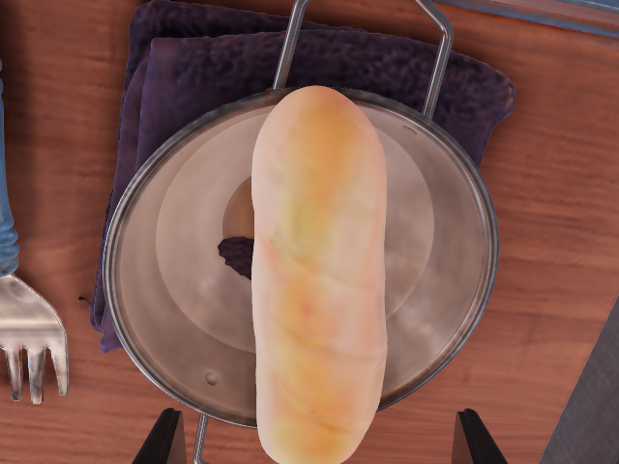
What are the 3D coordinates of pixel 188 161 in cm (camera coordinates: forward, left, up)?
(17.5, 3.1, 1.8)

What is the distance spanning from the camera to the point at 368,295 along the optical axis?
15.4cm

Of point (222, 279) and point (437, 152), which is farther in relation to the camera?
point (222, 279)

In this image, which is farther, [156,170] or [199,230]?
[199,230]

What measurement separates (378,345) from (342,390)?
1.3 centimetres

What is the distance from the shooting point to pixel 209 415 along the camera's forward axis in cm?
18.8

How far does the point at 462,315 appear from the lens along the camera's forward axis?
18.7 cm

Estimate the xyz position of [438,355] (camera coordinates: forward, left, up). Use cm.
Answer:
(19.1, -3.5, -3.4)

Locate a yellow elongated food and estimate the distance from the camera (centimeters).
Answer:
(344,333), 15.6 centimeters

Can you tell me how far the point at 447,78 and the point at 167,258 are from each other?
0.291 ft

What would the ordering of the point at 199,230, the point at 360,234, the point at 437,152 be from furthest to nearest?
1. the point at 199,230
2. the point at 437,152
3. the point at 360,234

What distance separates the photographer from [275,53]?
174mm

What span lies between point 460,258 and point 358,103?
5.8 centimetres

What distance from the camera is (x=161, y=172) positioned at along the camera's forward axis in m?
0.166

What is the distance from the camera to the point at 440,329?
194mm

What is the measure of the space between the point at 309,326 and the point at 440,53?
67 millimetres

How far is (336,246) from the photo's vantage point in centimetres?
14.5

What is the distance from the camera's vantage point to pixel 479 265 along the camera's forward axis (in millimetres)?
181
